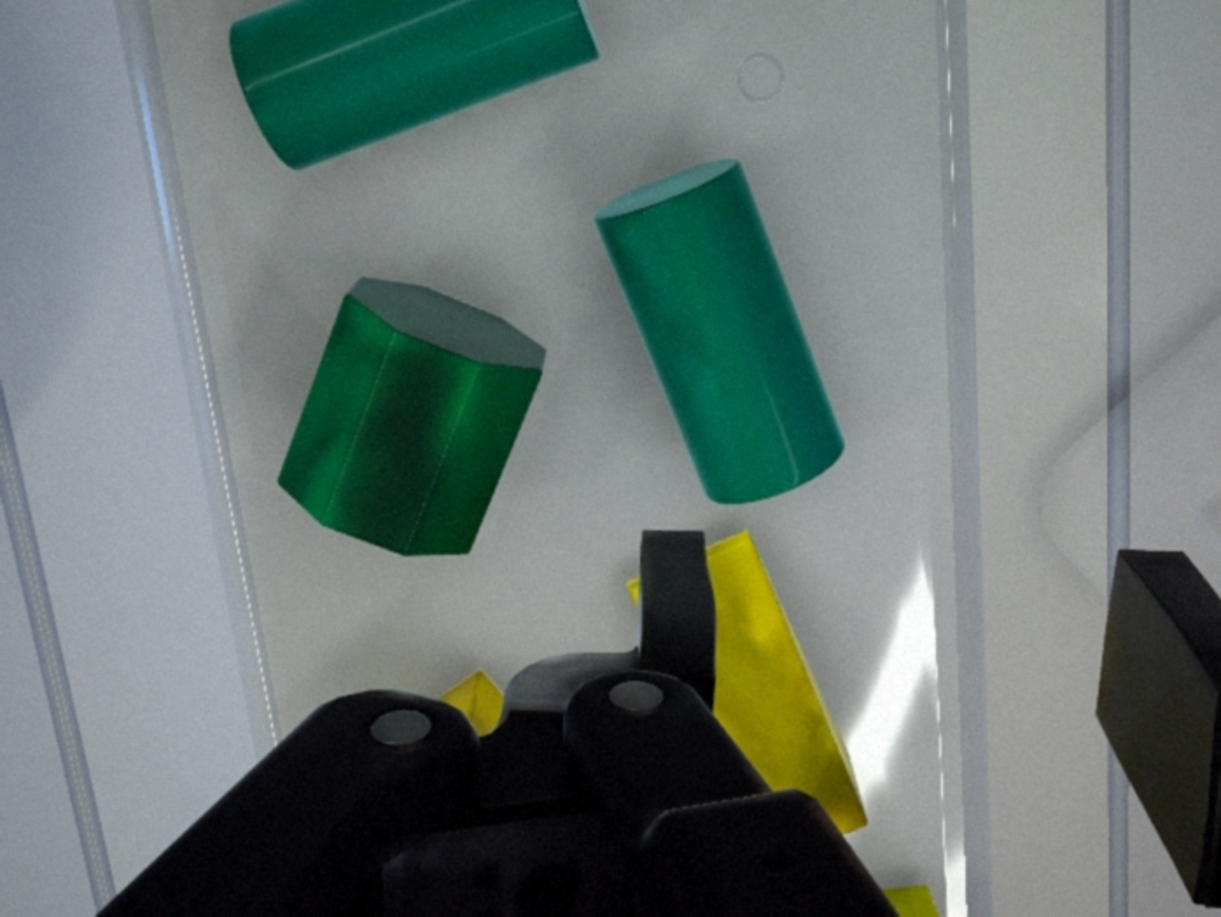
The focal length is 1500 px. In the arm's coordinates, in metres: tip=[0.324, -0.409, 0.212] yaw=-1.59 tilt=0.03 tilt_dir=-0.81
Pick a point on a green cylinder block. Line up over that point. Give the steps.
Green cylinder block: at (749, 385)
Spot straight below the gripper: (794, 357)
Offset right in the picture ≈ -0.009 m
Offset up in the picture ≈ -0.005 m
Picture right, in the arm's axes = (cos(yaw), sin(yaw)) = (cos(-1.59), sin(-1.59)) = (-0.019, -1.000)
Picture up, in the arm's axes = (-sin(yaw), cos(yaw)) = (1.000, -0.019)
Move = offset right * picture right + offset up * picture up = -0.009 * (-0.019, -1.000) + (-0.005) * (1.000, -0.019) = (-0.005, 0.009) m
New position = tip + move = (0.324, -0.409) + (-0.005, 0.009) = (0.319, -0.400) m
Distance to move = sqrt((-0.005)^2 + 0.009^2) = 0.010 m
Lined up before the move (within 0.02 m)? 0.010 < 0.02, so yes
